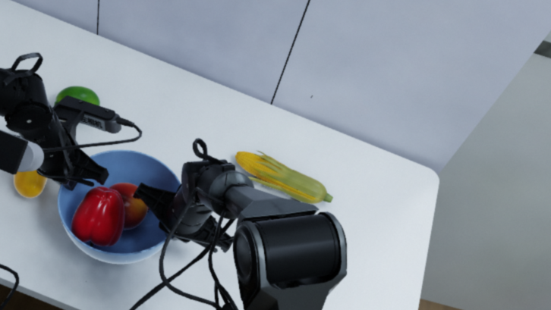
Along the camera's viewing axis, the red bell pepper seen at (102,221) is 0.97 m out.
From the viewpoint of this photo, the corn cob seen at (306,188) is 1.21 m away.
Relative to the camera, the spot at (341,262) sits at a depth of 0.60 m.
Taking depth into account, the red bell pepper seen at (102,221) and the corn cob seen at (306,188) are 0.40 m apart.
